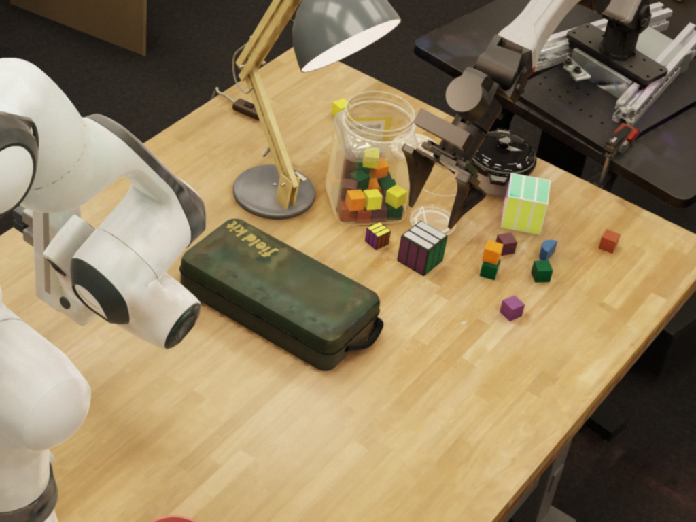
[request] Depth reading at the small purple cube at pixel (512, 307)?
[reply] 2.15 m
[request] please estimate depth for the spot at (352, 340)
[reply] 2.04 m
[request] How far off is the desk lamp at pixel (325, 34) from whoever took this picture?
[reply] 1.90 m
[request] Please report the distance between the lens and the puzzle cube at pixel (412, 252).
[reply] 2.21 m
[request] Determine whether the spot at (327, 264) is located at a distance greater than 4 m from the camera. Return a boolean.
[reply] False
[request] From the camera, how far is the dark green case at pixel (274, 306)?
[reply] 2.03 m
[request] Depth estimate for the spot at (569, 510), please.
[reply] 2.81 m
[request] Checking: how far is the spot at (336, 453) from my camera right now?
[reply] 1.92 m
